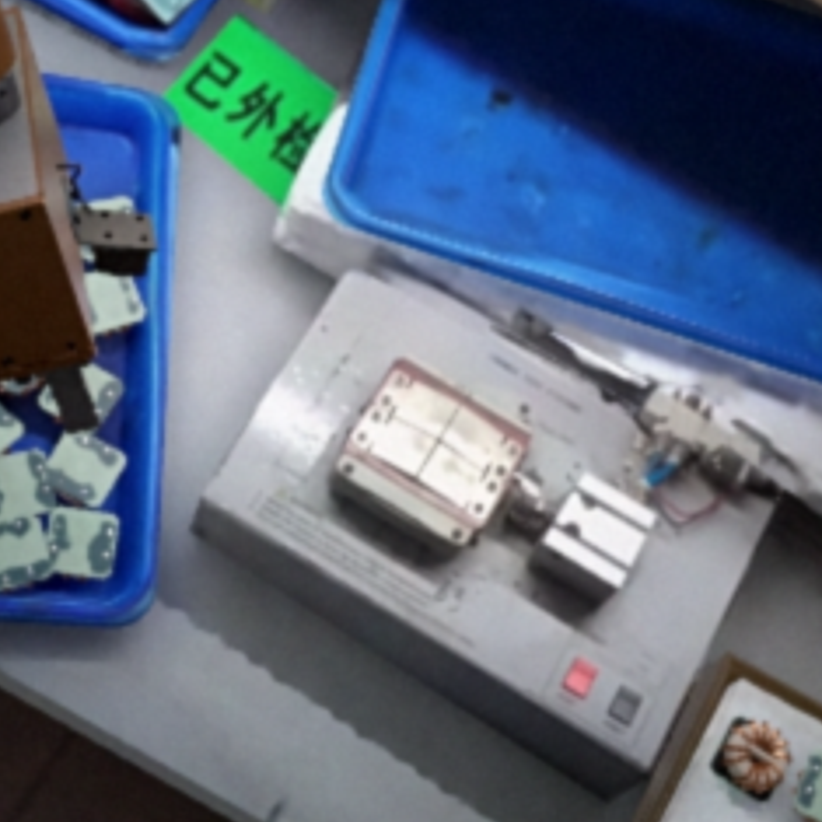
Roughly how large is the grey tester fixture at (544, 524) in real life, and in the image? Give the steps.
True size ≈ 27.4 cm
Opposite edges: (287, 357), (716, 636)
Apparent size = √((716 − 287)² + (636 − 357)²) = 512 px
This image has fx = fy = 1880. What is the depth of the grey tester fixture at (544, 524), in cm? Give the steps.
Depth = focal length × true size ÷ apparent size = 1880 × 27.4 ÷ 512 = 100.6 cm
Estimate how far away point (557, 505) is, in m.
1.019
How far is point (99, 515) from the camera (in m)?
1.001
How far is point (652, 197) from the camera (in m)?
1.118
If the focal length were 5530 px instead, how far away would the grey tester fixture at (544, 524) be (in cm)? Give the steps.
Depth = focal length × true size ÷ apparent size = 5530 × 27.4 ÷ 512 = 295.9 cm
